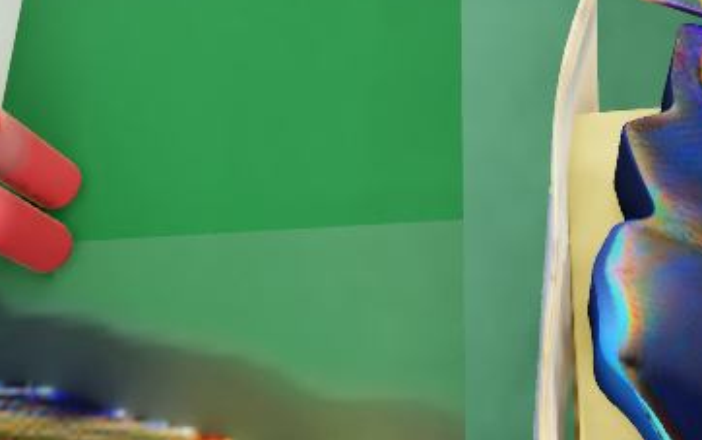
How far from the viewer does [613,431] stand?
65.0 centimetres

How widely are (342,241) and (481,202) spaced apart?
26.4 centimetres

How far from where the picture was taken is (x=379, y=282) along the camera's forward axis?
1.407m

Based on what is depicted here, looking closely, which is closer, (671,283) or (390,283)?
(671,283)

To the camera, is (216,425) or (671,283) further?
(216,425)

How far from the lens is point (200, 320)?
146.6 centimetres

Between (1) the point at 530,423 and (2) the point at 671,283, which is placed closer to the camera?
(2) the point at 671,283

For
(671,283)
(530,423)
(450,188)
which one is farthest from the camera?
(450,188)

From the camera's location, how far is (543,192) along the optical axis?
139.1 centimetres

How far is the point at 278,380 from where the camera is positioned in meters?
1.385

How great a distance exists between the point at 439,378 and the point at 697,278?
810 millimetres

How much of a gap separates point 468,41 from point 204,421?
867 mm

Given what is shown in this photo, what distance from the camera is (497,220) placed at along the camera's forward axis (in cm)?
139.4

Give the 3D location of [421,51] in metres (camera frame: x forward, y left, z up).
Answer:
(1.560, -0.139, 0.328)

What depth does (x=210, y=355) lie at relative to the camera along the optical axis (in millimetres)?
1435

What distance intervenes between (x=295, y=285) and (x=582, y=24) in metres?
0.866

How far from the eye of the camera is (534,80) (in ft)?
4.846

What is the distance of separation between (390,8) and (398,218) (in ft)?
1.489

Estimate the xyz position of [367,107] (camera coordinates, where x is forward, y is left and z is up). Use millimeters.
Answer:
(1544, -33, 216)

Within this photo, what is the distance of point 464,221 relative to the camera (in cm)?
140.8

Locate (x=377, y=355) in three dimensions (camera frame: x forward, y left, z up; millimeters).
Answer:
(1358, -45, -236)

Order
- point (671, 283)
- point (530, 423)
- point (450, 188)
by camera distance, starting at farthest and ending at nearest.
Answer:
point (450, 188) → point (530, 423) → point (671, 283)

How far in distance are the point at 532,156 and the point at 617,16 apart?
0.321 meters
